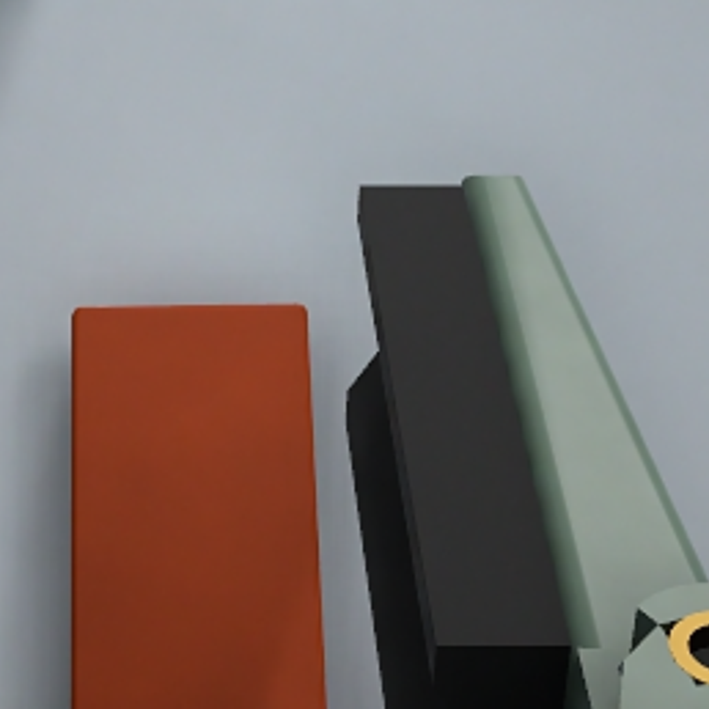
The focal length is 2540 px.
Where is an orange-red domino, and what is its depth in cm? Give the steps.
Pixel: (218, 578)
Edge pixels: (71, 505), (316, 505)
Span in pixels = 316 - 71 = 245 px
Actual span ≈ 2.0 cm
Depth = focal length · actual span / span in pixels = 2540 · 2.0 / 245 = 20.7 cm
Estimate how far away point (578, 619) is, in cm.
14.2
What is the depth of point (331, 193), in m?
0.234
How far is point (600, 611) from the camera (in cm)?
14.2
